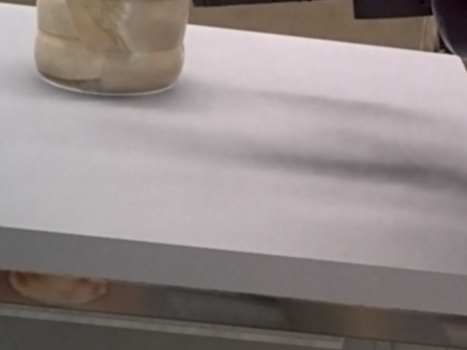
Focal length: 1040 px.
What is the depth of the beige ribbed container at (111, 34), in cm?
71.6
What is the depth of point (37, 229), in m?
0.49
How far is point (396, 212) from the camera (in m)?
0.57
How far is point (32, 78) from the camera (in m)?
0.74
